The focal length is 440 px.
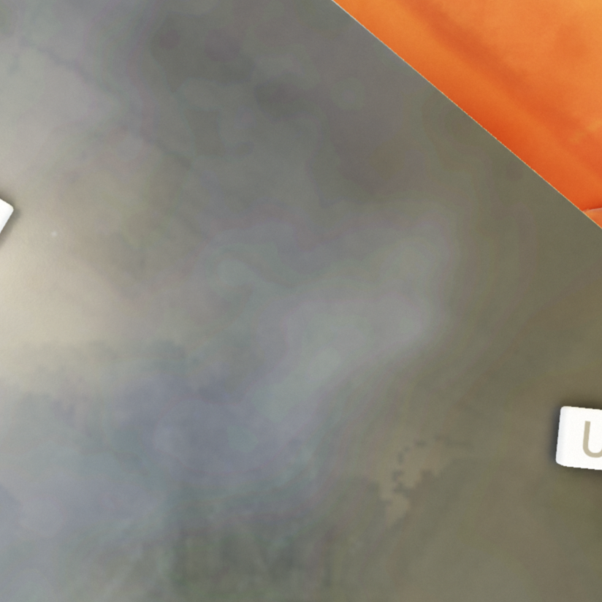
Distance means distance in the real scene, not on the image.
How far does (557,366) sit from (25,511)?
178 mm

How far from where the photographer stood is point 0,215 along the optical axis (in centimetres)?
13.0

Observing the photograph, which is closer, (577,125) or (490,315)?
(490,315)

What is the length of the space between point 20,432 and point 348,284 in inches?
4.58

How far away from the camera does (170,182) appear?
14.3 cm

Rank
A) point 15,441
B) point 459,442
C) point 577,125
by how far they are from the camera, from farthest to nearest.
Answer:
point 577,125, point 459,442, point 15,441

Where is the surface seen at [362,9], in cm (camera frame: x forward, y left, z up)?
(64.1, -7.2, 37.5)

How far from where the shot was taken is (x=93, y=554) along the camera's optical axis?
127 mm

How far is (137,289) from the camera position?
13.8cm

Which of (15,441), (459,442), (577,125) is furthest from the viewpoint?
(577,125)

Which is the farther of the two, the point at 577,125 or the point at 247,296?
the point at 577,125

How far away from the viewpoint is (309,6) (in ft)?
0.512

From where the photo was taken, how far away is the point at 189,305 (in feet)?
0.459

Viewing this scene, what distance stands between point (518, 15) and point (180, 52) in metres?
0.512

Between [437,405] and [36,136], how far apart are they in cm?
15.6

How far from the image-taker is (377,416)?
5.72 inches

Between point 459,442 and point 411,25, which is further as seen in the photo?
point 411,25

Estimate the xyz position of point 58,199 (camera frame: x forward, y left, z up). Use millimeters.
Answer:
(137, 79, 32)

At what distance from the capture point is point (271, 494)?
0.451 ft

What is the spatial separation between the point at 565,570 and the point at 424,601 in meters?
0.047

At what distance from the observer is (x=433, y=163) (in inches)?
6.18

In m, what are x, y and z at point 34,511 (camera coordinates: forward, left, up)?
(0.125, 0.086, -0.068)
